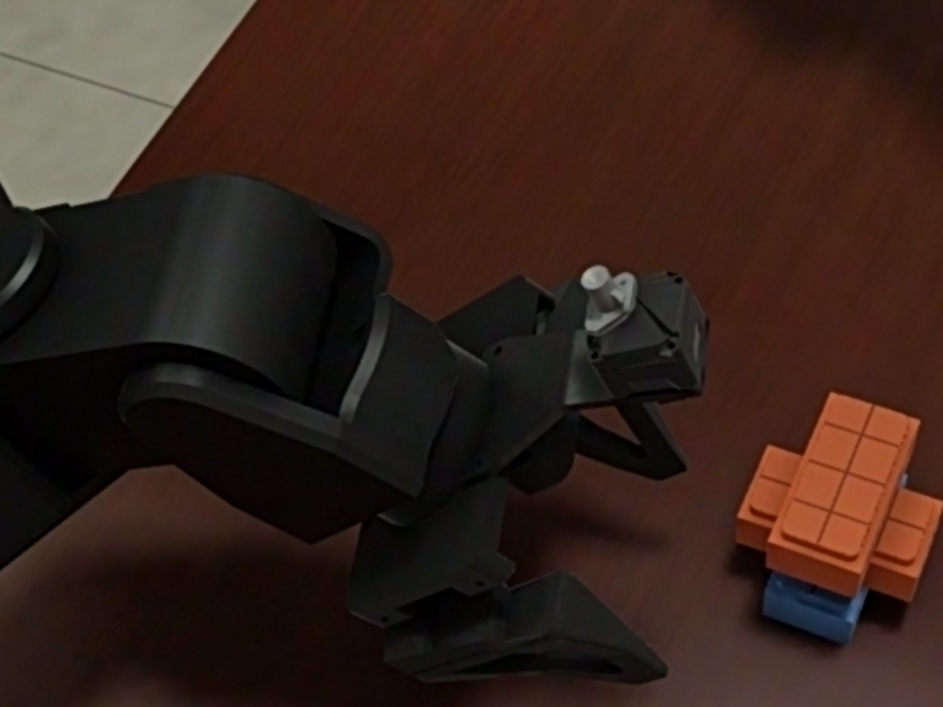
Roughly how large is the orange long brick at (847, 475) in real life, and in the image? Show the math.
Physical span ~ 6.5 cm
Opposite edges: (807, 581), (875, 405)
Span in pixels = sqrt((875 - 807)**2 + (581 - 405)**2) = 189 px
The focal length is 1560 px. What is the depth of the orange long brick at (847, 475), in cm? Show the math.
Distance = focal length * physical span / span in pixels = 1560 * 6.5 / 189 = 53.7 cm
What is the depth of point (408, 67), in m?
0.740
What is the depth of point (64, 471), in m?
0.483
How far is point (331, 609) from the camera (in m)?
0.592
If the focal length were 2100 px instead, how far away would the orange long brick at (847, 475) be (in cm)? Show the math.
Distance = focal length * physical span / span in pixels = 2100 * 6.5 / 189 = 72.2 cm
